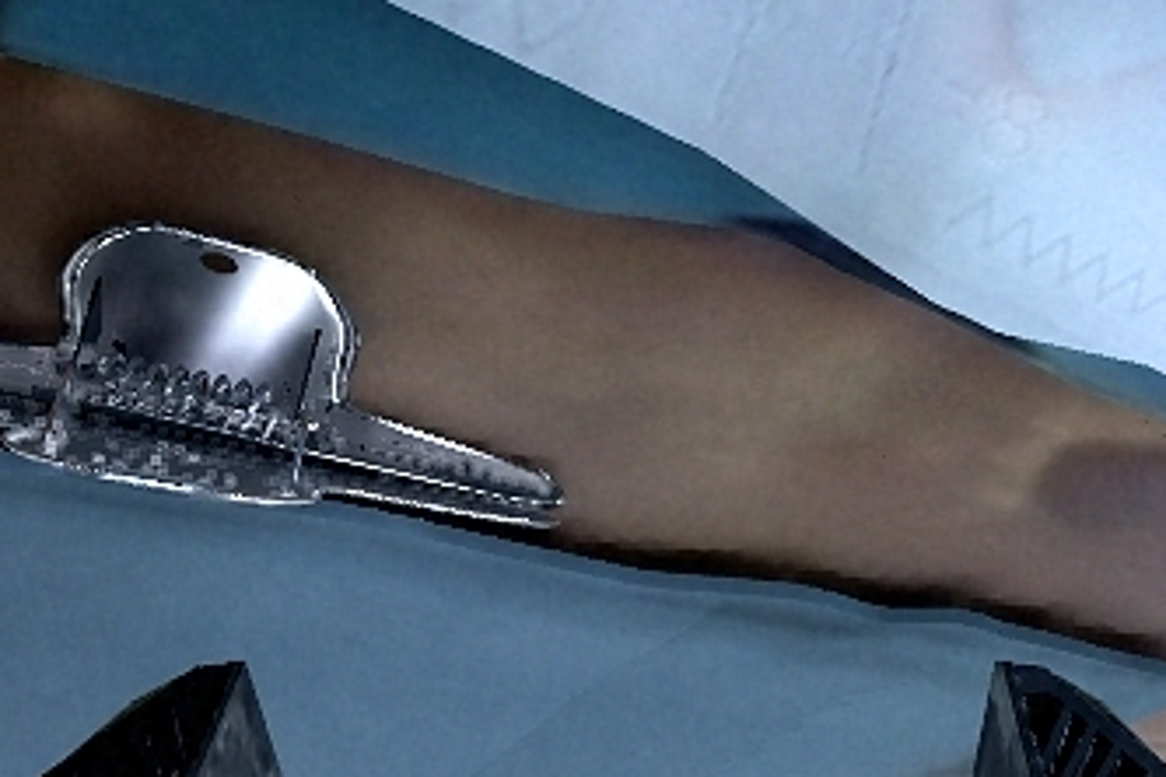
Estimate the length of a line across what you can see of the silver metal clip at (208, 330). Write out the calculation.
True size ≈ 4.3 cm
Edge pixels: (176, 493), (227, 238)
Apparent size = √((227 - 176)² + (493 - 238)²) = 260 px
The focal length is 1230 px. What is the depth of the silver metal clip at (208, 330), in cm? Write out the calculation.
Distance from the camera = focal length · true size / apparent size = 1230 · 4.3 / 260 = 20.3 cm
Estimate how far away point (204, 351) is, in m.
0.222
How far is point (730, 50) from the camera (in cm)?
14.8
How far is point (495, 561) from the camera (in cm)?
26.6
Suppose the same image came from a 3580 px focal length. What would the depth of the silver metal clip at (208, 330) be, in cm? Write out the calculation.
Distance from the camera = focal length · true size / apparent size = 3580 · 4.3 / 260 = 59.2 cm
